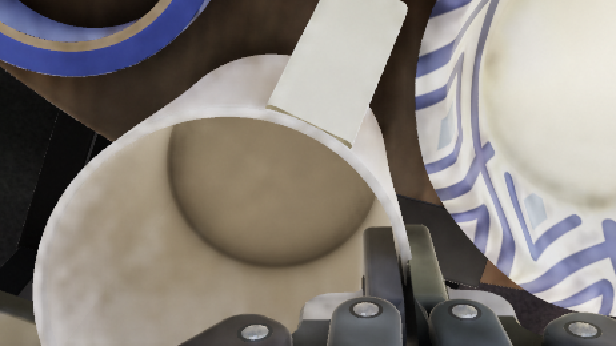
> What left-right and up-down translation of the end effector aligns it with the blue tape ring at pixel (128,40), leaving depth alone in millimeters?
79 millimeters left and 41 millimeters up
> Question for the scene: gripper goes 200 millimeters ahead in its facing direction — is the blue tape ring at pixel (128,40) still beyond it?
no
